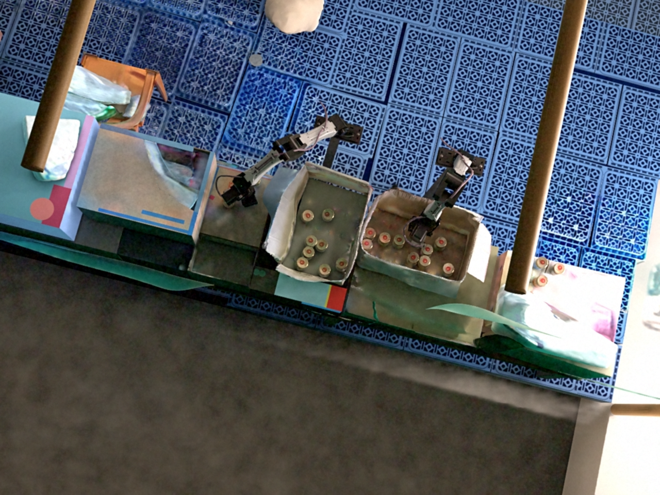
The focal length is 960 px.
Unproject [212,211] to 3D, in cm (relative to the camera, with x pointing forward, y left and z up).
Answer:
(421.2, 51.6, 16.0)

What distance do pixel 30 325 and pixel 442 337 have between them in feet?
7.20

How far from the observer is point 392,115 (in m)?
5.14

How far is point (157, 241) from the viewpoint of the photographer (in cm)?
417.2

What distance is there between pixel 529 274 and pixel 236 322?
108.50 inches

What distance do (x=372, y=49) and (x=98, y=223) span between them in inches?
73.83

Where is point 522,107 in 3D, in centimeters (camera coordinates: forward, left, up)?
(520.9, -104.5, 76.2)

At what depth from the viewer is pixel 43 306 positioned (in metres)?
5.00

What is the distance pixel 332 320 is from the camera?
4704 mm

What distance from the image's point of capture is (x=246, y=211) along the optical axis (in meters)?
4.22

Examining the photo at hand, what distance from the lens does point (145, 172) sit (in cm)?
395.2

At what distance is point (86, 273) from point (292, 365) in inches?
46.67

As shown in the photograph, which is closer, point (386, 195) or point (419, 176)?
point (386, 195)

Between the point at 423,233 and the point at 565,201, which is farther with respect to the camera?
the point at 565,201

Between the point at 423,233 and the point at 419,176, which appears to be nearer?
the point at 423,233

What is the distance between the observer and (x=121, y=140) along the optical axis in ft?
13.01

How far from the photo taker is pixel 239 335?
16.579ft
